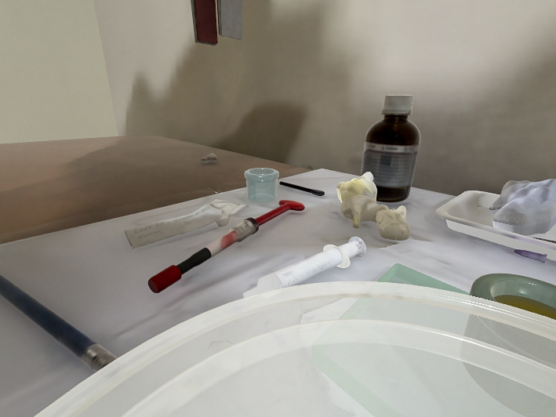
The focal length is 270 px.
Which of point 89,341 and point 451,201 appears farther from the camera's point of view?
point 451,201

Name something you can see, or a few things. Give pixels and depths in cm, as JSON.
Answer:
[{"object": "white paper strip", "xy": [202, 217], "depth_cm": 22.7}, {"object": "brown bottle", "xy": [394, 135], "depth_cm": 25.1}, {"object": "crumpled white tissue", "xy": [536, 212], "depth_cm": 19.7}]

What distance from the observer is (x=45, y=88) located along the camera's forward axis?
100.9 cm

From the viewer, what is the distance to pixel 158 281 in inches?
5.53

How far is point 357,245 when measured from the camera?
6.86 inches

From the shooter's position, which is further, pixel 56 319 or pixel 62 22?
pixel 62 22

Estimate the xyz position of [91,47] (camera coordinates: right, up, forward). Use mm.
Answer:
(-752, 650, 1071)

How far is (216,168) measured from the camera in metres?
0.420

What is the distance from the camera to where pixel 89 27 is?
1049 mm

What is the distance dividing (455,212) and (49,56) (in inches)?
54.58

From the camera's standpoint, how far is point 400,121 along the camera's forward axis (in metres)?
0.256

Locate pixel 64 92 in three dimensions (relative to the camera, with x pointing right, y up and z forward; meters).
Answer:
(-0.842, 0.457, 1.052)

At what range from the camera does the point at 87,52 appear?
42.01 inches

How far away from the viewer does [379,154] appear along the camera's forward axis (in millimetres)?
262

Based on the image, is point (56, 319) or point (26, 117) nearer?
point (56, 319)

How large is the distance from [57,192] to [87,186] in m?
0.030

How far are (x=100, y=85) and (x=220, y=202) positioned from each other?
1217 mm

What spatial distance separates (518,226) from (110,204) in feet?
1.174
